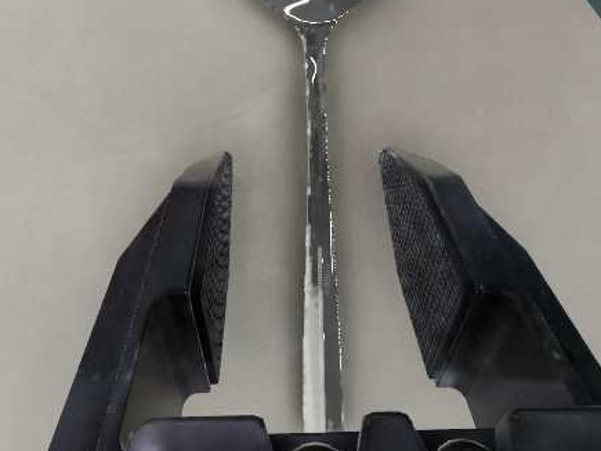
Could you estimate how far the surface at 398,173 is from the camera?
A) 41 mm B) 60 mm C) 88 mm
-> C)
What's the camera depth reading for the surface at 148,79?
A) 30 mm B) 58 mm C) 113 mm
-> C)
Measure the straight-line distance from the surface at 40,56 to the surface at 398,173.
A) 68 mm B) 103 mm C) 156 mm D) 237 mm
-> B)
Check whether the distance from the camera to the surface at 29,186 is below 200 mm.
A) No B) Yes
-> B)
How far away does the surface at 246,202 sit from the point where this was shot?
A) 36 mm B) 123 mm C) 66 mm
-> B)
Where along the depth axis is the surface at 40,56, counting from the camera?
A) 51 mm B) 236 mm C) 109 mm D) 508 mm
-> C)
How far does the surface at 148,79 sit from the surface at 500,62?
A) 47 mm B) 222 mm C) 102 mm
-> C)
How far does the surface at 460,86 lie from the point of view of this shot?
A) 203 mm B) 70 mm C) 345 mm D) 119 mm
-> D)
